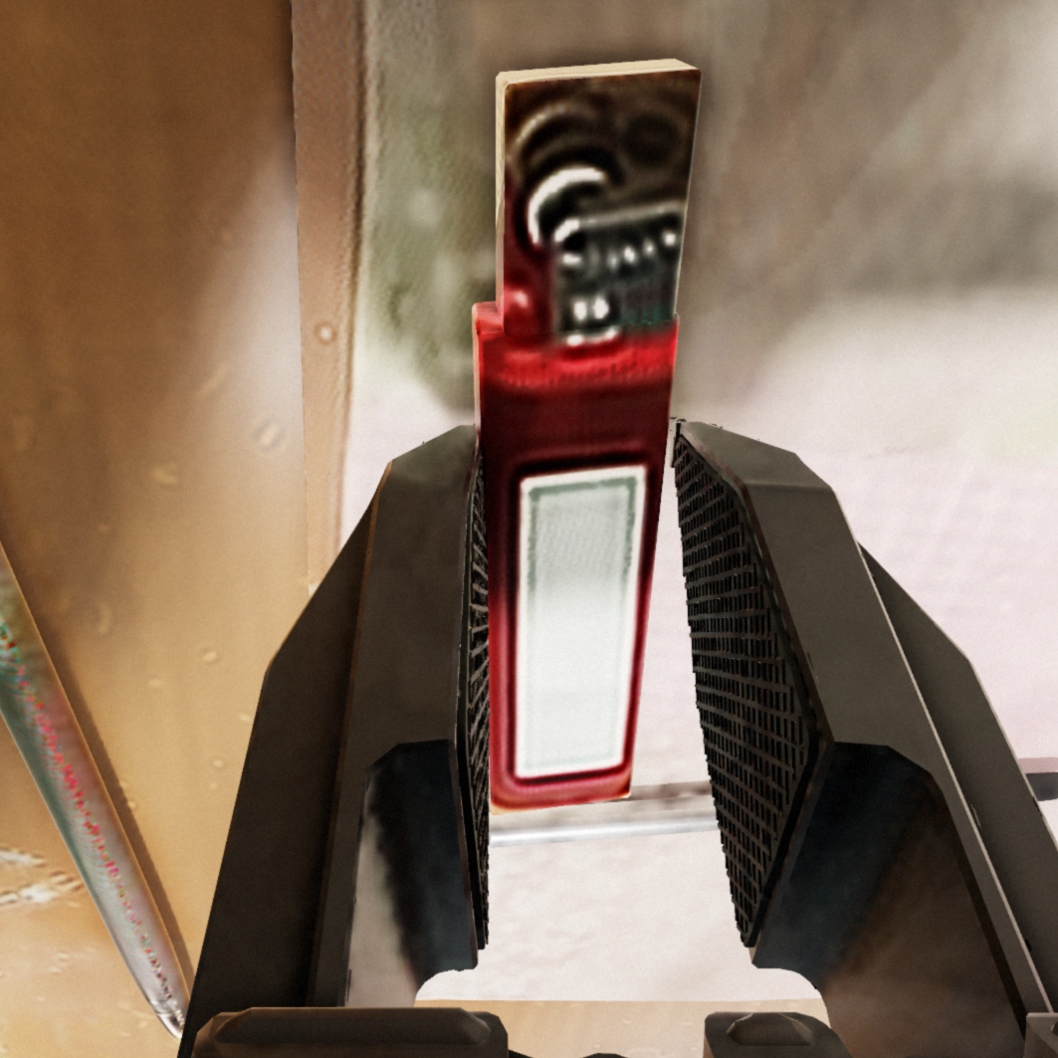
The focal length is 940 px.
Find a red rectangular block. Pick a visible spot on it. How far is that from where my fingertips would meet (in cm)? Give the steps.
Where the fingertips would meet: pixel (564, 440), depth ≈ 10.4 cm
Red rectangular block: pixel (553, 373), depth ≈ 8.8 cm
Forward = object depth - fingertip depth = 8.8 - 10.4 = -1.6 cm
Right of the fingertips ≈ -0.2 cm
Down from the fingertips ≈ -0.4 cm
Distance = sqrt(forward^2 + right^2 + down^2) = sqrt((-1.6)^2 + (-0.2)^2 + (-0.4)^2) = 1.7 cm
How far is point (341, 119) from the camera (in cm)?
9.4
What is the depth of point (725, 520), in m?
0.078
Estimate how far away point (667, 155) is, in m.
0.078
